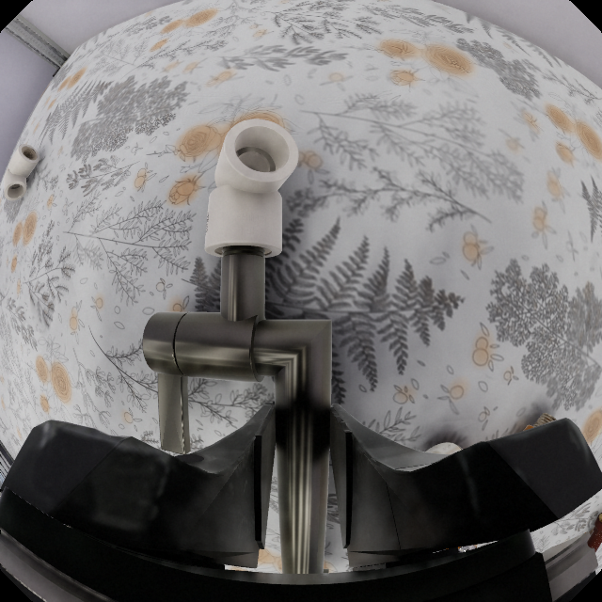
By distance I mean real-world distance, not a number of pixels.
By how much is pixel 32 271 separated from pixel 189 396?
9.24 inches

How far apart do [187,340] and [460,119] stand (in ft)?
0.70

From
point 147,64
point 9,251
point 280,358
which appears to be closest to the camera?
point 280,358

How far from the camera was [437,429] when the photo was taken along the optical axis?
13.6cm

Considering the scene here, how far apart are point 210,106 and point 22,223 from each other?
0.28 metres

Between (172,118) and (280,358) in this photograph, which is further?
(172,118)

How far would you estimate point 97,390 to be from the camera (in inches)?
6.84

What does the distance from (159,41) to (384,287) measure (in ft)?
1.15

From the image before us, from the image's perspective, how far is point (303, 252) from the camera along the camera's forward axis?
0.15 m

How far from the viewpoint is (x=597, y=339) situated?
0.12 metres

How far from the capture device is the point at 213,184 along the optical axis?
16.1 centimetres

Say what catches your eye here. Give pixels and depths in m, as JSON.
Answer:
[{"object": "grey metal faucet", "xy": [304, 461], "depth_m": 0.111}]

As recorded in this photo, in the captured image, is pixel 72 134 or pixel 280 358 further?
pixel 72 134

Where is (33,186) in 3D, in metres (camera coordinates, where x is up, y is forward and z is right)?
(0.139, 0.205, -0.327)

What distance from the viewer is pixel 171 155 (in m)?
0.17

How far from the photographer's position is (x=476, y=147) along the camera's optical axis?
5.37 inches

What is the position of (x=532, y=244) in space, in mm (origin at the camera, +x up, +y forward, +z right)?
(36, 129, 146)

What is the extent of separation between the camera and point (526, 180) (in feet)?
0.43
